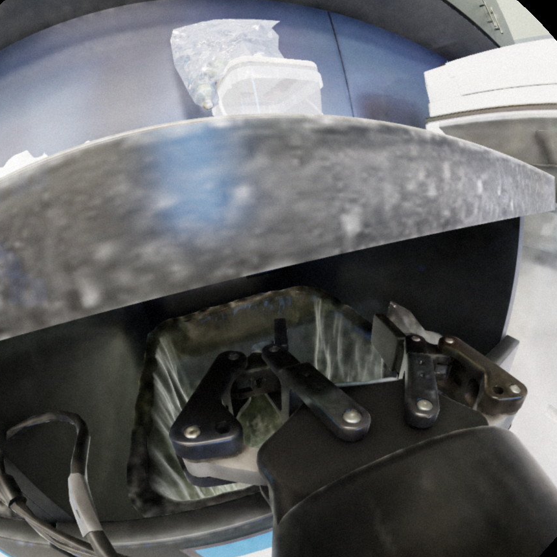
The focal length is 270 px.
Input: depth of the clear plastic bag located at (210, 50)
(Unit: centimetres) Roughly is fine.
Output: About 40 centimetres from the camera.
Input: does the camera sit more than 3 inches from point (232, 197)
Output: no
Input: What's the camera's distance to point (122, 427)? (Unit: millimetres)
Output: 242 millimetres, roughly.
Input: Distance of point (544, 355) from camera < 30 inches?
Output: yes
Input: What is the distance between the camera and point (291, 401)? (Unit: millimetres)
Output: Somewhere near 98 millimetres.
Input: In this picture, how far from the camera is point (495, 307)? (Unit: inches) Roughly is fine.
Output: Approximately 9 inches.
